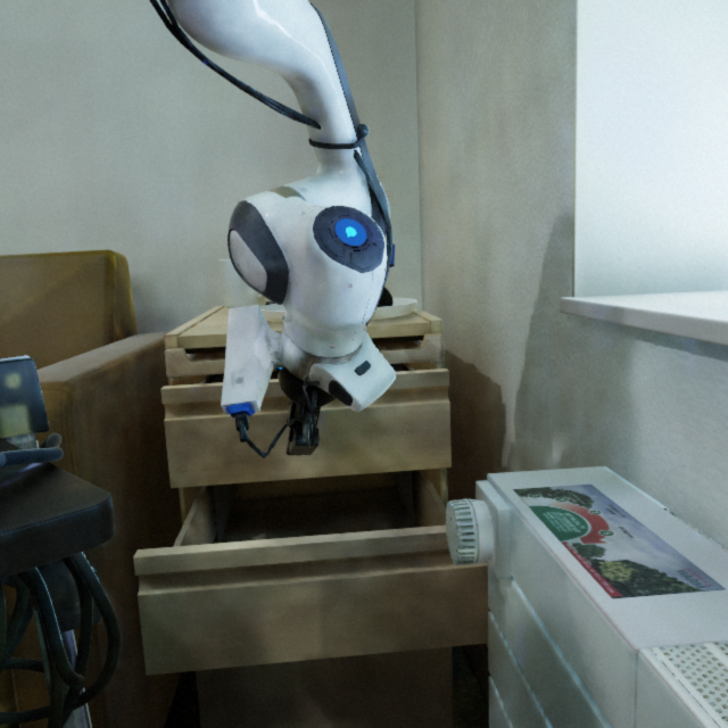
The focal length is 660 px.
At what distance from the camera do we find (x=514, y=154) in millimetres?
898

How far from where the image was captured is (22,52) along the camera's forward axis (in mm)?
1505

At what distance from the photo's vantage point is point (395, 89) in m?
1.591

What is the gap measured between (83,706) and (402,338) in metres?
0.647

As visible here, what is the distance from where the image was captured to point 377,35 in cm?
156.8

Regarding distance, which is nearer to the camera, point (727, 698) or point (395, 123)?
point (727, 698)

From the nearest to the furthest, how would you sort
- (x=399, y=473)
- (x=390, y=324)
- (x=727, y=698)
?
(x=727, y=698), (x=390, y=324), (x=399, y=473)

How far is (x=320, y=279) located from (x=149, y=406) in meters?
0.645

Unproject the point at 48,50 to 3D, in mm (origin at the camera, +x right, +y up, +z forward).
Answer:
(-724, 719, 1509)

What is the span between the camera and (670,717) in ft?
1.085

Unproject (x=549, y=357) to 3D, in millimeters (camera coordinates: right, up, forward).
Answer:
(228, 8, 807)

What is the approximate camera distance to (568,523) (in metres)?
0.526

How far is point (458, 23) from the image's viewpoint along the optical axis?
3.805 ft

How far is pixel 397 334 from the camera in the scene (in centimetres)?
94.0

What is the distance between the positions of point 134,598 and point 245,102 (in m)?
1.136

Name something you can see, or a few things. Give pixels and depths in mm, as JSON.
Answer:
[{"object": "white plate", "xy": [382, 312], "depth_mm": 984}]

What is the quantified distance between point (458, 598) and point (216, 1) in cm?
63.1

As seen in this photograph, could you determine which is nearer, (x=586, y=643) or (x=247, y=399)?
(x=586, y=643)
